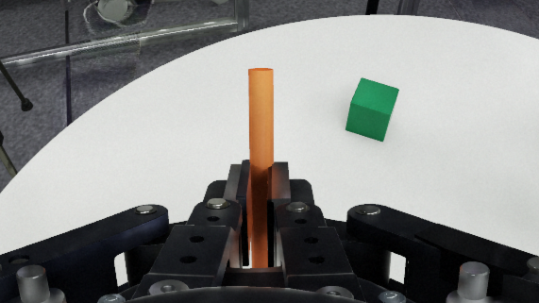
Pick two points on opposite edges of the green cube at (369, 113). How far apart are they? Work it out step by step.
Real span ≈ 6.7 cm
Opposite edges: (363, 135), (379, 83)
Apparent span = √((379 - 363)² + (135 - 83)²) = 54 px
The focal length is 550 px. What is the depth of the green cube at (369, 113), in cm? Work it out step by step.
Distance = focal length · real span / apparent span = 550 · 6.7 / 54 = 68.2 cm
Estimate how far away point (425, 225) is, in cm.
12.4
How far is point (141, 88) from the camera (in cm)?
70.5
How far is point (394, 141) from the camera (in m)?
0.660
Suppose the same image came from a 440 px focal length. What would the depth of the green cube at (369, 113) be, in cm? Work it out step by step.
Distance = focal length · real span / apparent span = 440 · 6.7 / 54 = 54.6 cm
